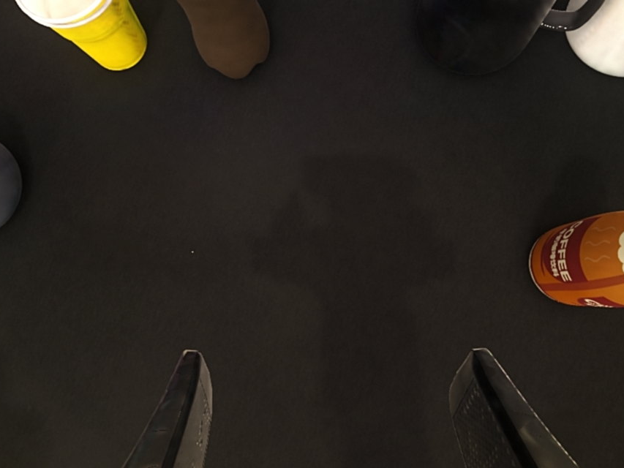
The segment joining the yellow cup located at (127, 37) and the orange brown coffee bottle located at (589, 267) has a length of 0.370 m.
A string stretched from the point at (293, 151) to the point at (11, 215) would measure 0.242 m.
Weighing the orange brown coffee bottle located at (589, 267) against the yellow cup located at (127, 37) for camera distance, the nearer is the orange brown coffee bottle.
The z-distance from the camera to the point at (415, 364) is 0.338 m.
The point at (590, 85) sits 0.365 m from the camera.
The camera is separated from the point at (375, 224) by 0.354 m.
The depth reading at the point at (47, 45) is 0.385 m.
